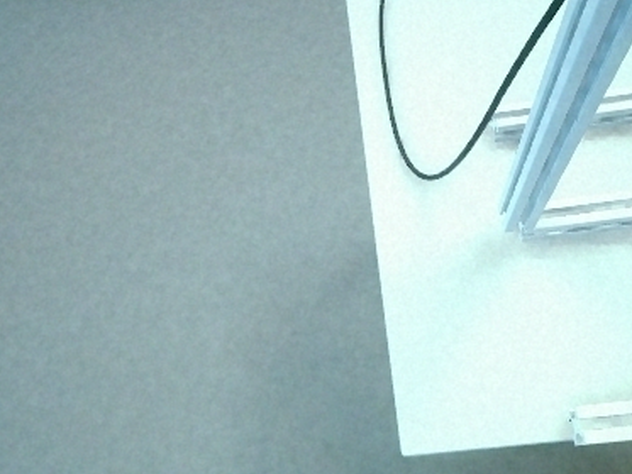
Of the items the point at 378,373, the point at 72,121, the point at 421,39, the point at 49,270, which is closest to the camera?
the point at 421,39

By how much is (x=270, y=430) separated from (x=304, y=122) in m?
0.733

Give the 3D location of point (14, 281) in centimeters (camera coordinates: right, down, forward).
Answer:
(-70.3, 10.5, 117.8)

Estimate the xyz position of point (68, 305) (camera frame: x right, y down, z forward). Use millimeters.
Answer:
(-555, 154, 1124)

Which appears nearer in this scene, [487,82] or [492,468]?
[487,82]

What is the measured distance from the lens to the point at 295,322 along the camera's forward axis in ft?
3.313

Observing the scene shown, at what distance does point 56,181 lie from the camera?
4.223 feet

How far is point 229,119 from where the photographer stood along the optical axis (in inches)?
50.33

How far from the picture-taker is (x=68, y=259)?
117.7 centimetres

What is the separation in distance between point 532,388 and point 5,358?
115.6cm

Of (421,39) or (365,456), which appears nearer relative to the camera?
(421,39)

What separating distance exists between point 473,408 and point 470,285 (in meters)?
0.079

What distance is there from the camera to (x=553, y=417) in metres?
0.275

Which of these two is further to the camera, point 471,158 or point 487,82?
point 487,82

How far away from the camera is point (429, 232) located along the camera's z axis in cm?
33.9

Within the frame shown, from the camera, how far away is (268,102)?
1.281 m

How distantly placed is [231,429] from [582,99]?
2.963 ft

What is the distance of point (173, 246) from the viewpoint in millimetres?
1142

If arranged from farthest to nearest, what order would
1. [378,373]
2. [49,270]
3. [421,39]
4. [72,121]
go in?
[72,121] → [49,270] → [378,373] → [421,39]

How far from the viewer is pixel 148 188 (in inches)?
48.30

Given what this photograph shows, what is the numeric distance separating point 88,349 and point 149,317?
142 mm

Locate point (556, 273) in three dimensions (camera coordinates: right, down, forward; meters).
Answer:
(0.161, 0.024, 0.310)

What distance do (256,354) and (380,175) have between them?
714 mm
